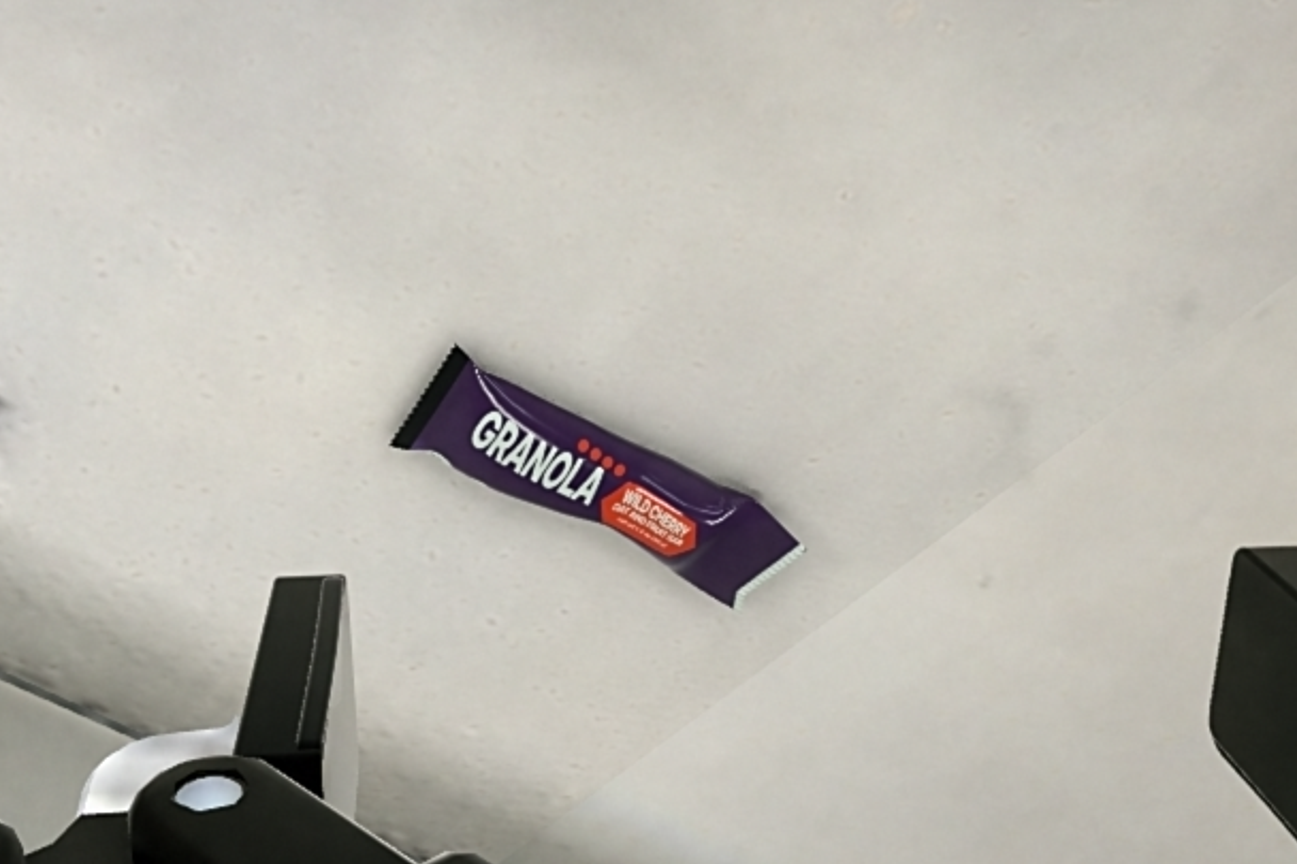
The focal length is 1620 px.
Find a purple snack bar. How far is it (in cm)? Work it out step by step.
Pixel: (690, 540)
Edge pixels: (422, 394), (771, 574)
Apparent span = √((771 − 422)² + (574 − 394)²) = 393 px
Real span ≈ 13.5 cm
Distance = focal length × real span / apparent span = 1620 × 13.5 / 393 = 55.6 cm
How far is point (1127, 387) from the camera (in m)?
0.521
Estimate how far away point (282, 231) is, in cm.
50.0
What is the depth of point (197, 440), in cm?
56.2
